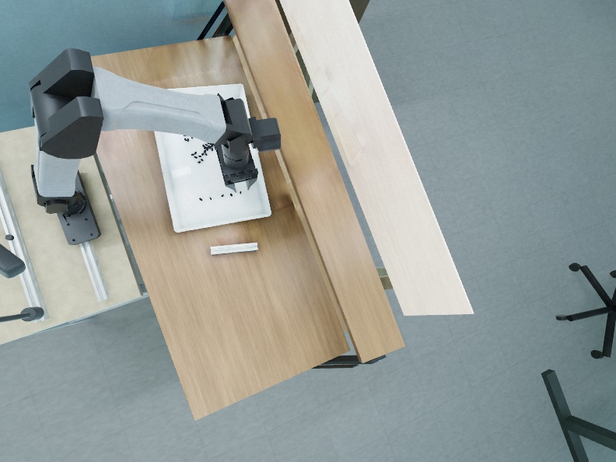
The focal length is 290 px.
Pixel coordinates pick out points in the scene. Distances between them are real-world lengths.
The distance from the spot at pixel x=395, y=132 to the spot at pixel x=261, y=394 is 1.36 m.
Between the spot at pixel x=261, y=394 and the spot at pixel x=377, y=65, the one more in the foreground is the spot at pixel x=261, y=394.
Of the spot at pixel x=43, y=327 and the spot at pixel x=88, y=349, the one in front from the camera's view is the spot at pixel x=43, y=327.
Between the spot at pixel x=446, y=225 and the spot at pixel x=127, y=291, the greater distance from the camera belongs to the spot at pixel x=446, y=225.
The depth of the spot at pixel x=395, y=132 is 0.67 m.
